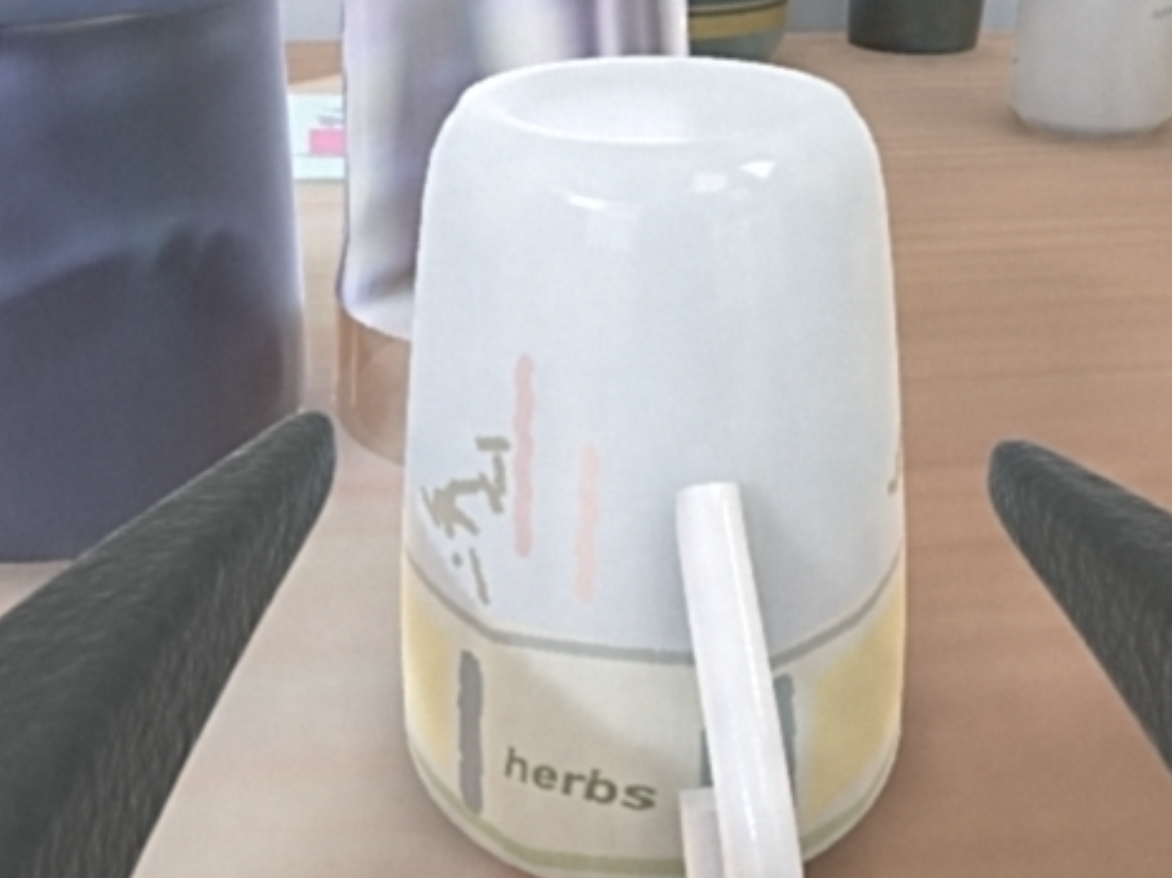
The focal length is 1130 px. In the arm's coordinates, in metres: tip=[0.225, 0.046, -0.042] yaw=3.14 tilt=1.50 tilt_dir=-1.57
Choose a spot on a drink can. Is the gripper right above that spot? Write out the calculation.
Drink can: pixel (1107, 51)
Where the gripper would land: (660, 702)
Offset right in the picture ≈ 0.172 m
Offset up in the picture ≈ 0.287 m
Picture right, in the arm's axes = (cos(yaw), sin(yaw)) = (cos(3.14), sin(3.14)) = (-1.000, 0.002)
Picture up, in the arm's axes = (-sin(yaw), cos(yaw)) = (-0.002, -1.000)
Move = offset right · picture right + offset up · picture up = 0.172 · (-1.000, 0.002) + 0.287 · (-0.002, -1.000) = (-0.173, -0.287) m
New position = tip + move = (0.225, 0.046) + (-0.173, -0.287) = (0.052, -0.241) m
Distance to move = √((-0.173)² + (-0.287)²) = 0.335 m
Lined up (within 0.02 m)? 0.335 ≥ 0.02, so no
